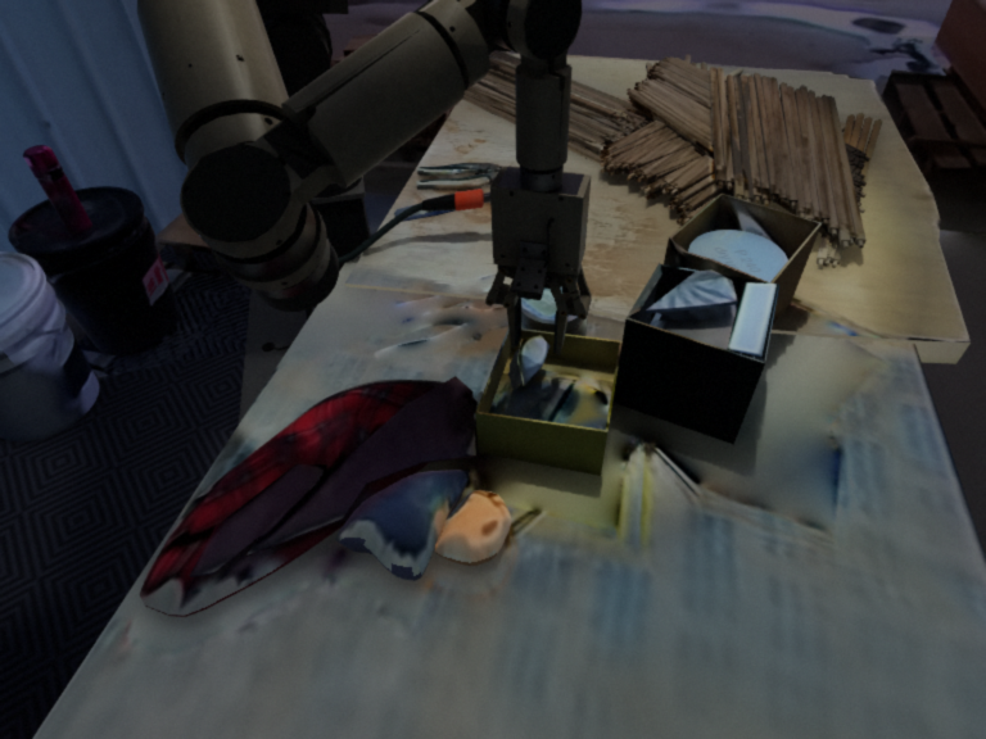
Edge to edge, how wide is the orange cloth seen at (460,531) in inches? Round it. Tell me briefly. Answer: I'd put it at 2 in.
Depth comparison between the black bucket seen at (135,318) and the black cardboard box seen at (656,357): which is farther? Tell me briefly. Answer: That's the black bucket.
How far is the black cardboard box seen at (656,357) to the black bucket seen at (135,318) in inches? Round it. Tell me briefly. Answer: Just about 66 in.
